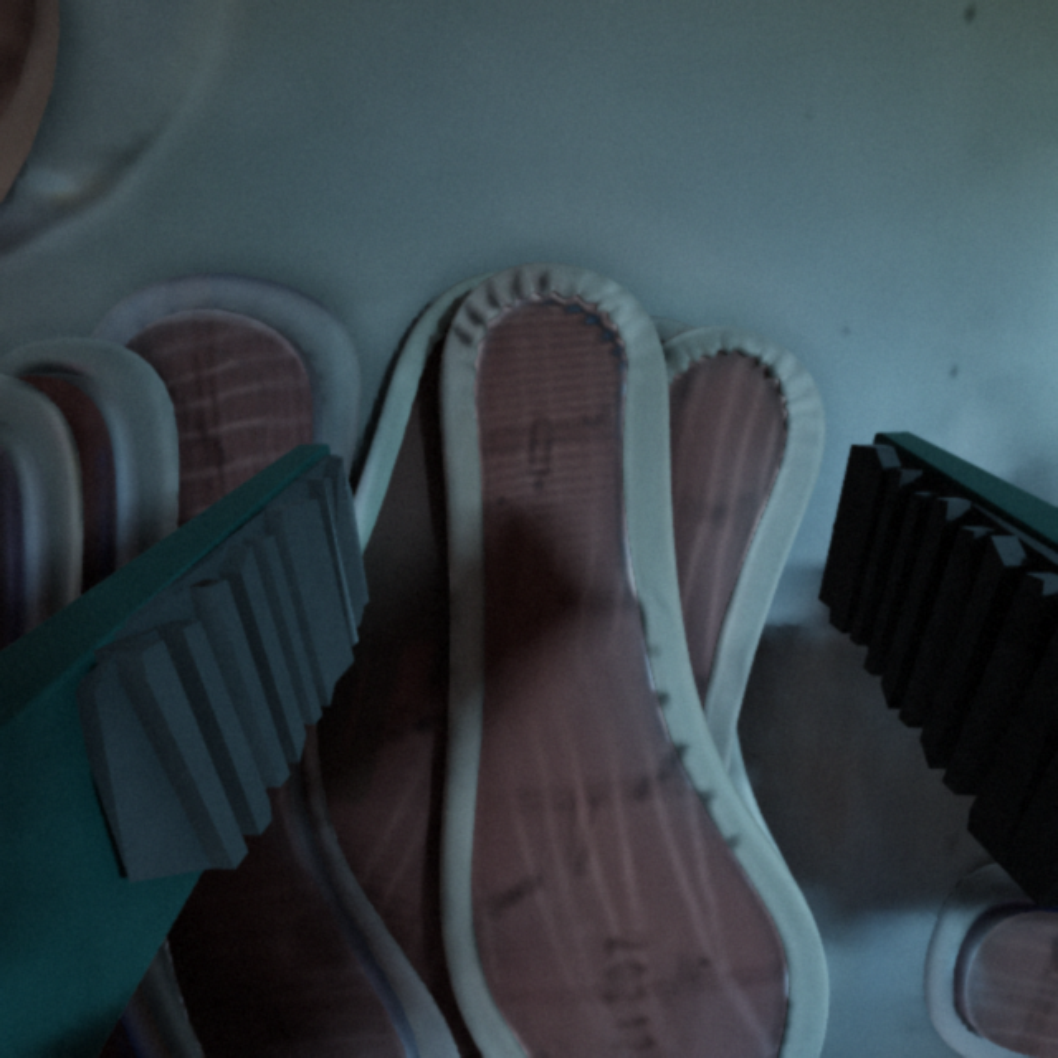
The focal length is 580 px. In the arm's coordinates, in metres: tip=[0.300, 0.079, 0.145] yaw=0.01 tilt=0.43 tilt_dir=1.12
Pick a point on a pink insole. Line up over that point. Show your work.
Pink insole: at (660, 870)
Spot straight below the gripper: (533, 507)
Offset right in the picture: about 0.022 m
Offset up in the picture: about -0.074 m
Picture right, in the arm's axes = (cos(yaw), sin(yaw)) = (cos(0.01), sin(0.01)) = (1.000, 0.010)
Picture up, in the arm's axes = (-sin(yaw), cos(yaw)) = (-0.010, 1.000)
Move = offset right * picture right + offset up * picture up = 0.022 * (1.000, 0.010) + (-0.074) * (-0.010, 1.000) = (0.023, -0.074) m
New position = tip + move = (0.300, 0.079) + (0.023, -0.074) = (0.323, 0.005) m
Length of the move = sqrt(0.023^2 + (-0.074)^2) = 0.077 m
Lined up already (within 0.02 m)? 0.077 >= 0.02, so no
